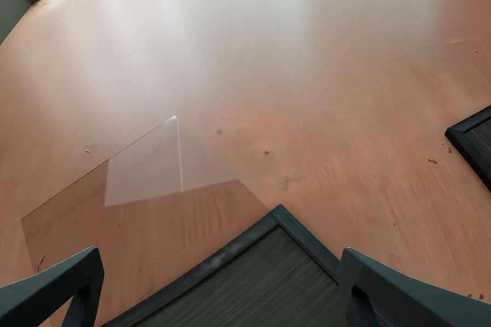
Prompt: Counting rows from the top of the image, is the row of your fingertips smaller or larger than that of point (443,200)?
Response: larger

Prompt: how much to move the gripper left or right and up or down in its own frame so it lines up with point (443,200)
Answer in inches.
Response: right: 11.5, down: 4.6

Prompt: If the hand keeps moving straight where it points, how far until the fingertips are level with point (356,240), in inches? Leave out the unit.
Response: 7.7

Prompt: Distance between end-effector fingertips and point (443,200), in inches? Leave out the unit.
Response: 14.9

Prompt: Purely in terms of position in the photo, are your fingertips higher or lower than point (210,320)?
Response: higher

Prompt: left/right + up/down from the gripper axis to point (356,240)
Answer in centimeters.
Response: right: 16.2, down: 15.4

